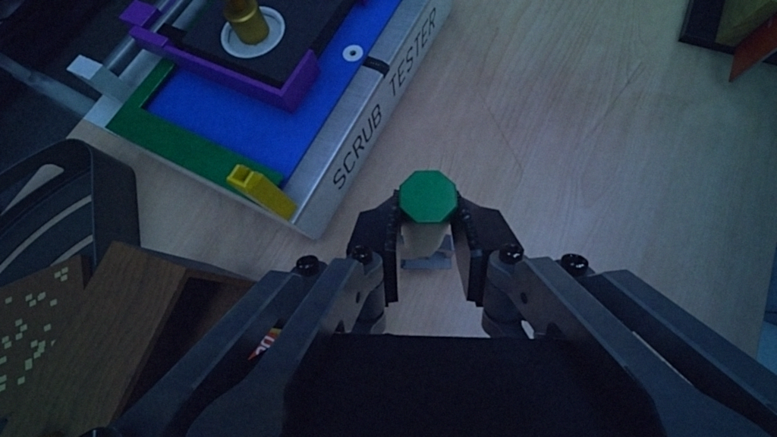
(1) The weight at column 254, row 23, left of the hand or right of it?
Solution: Left
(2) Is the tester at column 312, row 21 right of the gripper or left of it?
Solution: Left
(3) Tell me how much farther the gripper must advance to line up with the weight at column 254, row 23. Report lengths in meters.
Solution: 0.108 m
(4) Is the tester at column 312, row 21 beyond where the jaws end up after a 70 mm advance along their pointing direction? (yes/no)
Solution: Yes
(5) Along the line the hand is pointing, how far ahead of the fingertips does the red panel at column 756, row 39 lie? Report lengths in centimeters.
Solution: 16.5 cm
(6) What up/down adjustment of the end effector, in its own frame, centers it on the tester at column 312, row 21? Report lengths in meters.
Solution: Up 0.086 m
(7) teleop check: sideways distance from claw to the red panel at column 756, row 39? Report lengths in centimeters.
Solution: Right 26.4 cm
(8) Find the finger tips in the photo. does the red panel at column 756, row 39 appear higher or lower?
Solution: Higher
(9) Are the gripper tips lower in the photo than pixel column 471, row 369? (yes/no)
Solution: No
